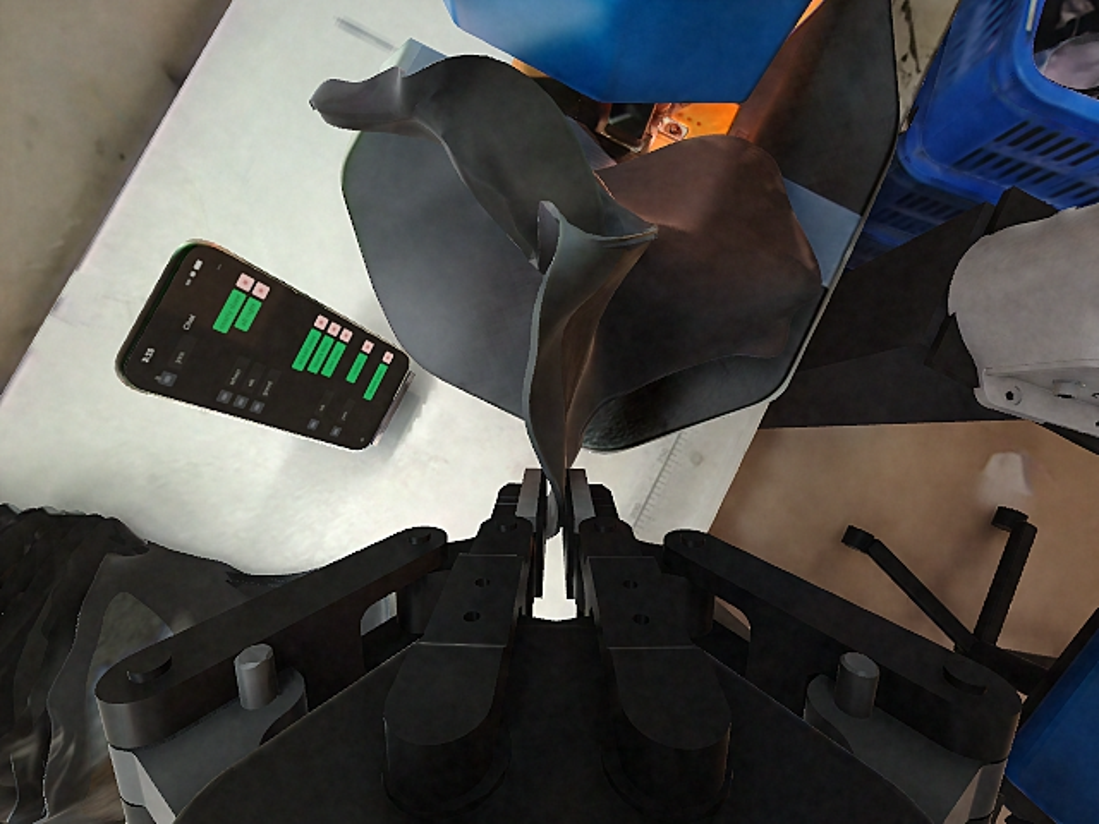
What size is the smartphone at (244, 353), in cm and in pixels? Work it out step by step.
Actual span ≈ 15.5 cm
Endpoints: (146, 301), (379, 426)
Span in the image = √((379 − 146)² + (426 − 301)²) = 264 px
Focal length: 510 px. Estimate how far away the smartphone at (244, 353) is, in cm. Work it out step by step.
Distance = focal length × actual span / span in the image = 510 × 15.5 / 264 = 29.9 cm
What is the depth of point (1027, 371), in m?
0.391
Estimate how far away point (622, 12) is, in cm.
13.7
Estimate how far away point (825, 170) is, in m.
0.249
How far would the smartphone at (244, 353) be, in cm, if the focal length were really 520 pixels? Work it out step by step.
Distance = focal length × actual span / span in the image = 520 × 15.5 / 264 = 30.5 cm
